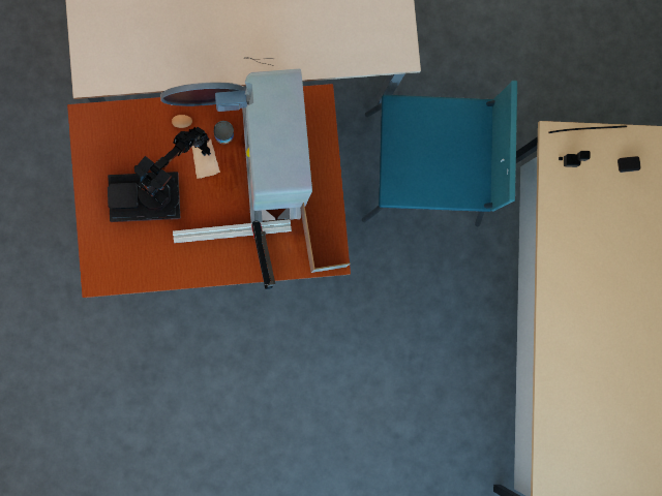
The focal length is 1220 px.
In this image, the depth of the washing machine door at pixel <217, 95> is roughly 12.8 feet.
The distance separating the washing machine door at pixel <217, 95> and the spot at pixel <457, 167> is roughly 3.4 feet.
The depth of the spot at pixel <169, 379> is 15.8 feet.
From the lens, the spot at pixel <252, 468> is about 15.8 feet away.
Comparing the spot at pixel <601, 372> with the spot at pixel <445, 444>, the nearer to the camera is the spot at pixel <601, 372>.
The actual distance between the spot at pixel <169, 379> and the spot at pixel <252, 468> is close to 1.6 feet.
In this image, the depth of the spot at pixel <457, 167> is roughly 14.8 feet.
